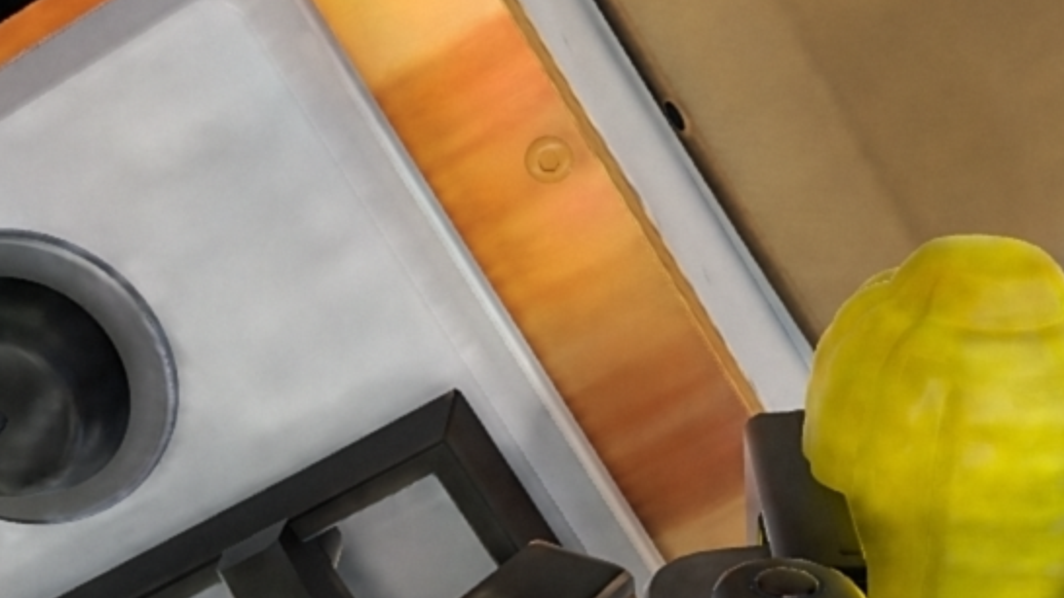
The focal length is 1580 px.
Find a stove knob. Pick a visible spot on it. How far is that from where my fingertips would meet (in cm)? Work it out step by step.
Where the fingertips would meet: pixel (930, 490), depth ~ 16.7 cm
Stove knob: pixel (2, 349), depth ~ 23.2 cm
Ahead = object depth - fingertip depth = 23.2 - 16.7 = 6.5 cm
Right of the fingertips ~ -12.3 cm
Down from the fingertips ~ -1.2 cm
Distance = sqrt(ahead**2 + right**2 + down**2) = sqrt(6.5**2 + (-12.3)**2 + (-1.2)**2) = 14.0 cm
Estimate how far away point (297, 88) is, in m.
0.232
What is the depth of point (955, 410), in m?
0.134
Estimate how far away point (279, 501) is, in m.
0.249
